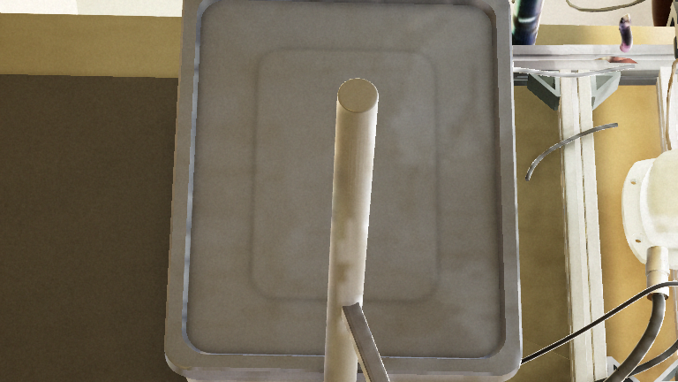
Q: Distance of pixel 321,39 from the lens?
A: 2.64 metres
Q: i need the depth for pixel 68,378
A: 2.60 metres
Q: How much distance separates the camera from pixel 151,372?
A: 2.60 metres
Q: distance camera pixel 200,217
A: 2.51 metres
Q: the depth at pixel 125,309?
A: 2.64 metres
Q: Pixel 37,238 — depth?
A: 2.69 metres
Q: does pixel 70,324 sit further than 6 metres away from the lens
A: No
